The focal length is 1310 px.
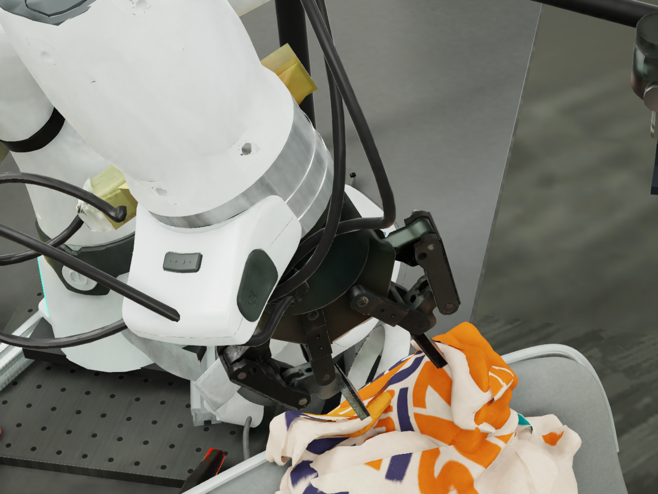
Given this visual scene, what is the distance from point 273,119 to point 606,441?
1.272ft

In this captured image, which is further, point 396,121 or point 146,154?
point 396,121

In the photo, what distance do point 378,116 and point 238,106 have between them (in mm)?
1045

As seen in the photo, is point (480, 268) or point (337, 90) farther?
point (480, 268)

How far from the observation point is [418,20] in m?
1.765

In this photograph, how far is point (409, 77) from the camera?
65.30 inches

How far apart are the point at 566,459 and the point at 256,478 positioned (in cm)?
18.7

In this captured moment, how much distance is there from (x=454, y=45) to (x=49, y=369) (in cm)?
72.0

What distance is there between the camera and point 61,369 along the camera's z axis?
4.210 ft

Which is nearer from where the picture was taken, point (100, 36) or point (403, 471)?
point (100, 36)

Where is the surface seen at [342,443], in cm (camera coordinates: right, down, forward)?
(0.8, 11.9, 79.6)

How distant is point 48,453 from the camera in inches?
47.28

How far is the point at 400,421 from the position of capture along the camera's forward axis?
2.589 feet

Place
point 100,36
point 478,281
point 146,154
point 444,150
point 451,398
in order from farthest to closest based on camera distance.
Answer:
point 444,150
point 478,281
point 451,398
point 146,154
point 100,36

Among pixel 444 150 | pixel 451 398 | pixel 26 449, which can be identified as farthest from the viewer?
pixel 444 150

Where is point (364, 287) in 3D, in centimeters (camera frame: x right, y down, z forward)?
(1.9, 2.1, 68.9)

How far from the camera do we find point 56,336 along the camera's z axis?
126.1 cm

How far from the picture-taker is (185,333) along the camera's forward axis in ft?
1.926

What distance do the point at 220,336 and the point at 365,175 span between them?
94.1 centimetres

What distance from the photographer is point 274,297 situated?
608 mm

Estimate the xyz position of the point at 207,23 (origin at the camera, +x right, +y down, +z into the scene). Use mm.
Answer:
(-50, -92, 539)

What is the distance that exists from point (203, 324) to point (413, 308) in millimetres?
177

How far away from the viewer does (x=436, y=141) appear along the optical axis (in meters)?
1.549
